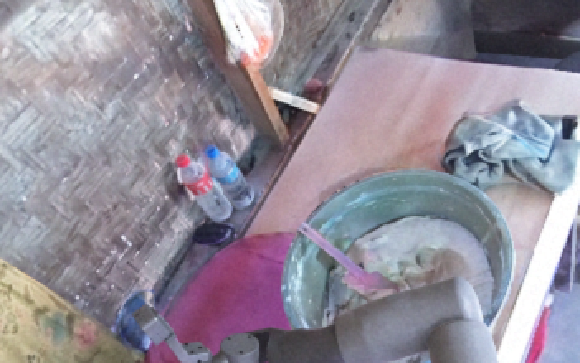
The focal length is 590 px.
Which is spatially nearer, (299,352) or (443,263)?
(299,352)

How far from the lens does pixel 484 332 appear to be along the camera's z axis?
721 millimetres

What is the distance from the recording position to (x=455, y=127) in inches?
51.61

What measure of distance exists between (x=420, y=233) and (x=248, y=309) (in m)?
0.41

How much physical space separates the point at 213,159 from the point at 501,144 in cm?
67.7

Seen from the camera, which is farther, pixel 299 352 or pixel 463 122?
pixel 463 122

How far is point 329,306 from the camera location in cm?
119.6

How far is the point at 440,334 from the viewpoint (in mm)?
727

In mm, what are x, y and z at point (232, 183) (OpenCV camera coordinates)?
(-145, 8, 1524)

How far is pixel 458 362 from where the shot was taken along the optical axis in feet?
2.27

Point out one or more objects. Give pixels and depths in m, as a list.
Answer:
- grey cloth (480, 155): 1.237 m
- dough bowl (357, 208): 1.212 m
- clear bottle (212, 193): 1.519 m
- pink plastic spatula (369, 292): 1.153 m

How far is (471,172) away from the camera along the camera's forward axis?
1.27 metres

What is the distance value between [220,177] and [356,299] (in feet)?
1.66

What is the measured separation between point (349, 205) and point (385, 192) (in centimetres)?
7.9

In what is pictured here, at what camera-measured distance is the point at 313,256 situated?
1181 mm

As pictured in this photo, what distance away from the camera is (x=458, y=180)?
43.14 inches

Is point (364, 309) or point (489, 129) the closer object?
point (364, 309)

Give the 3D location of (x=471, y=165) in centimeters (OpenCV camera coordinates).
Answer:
(39.2, -3.3, 125.0)
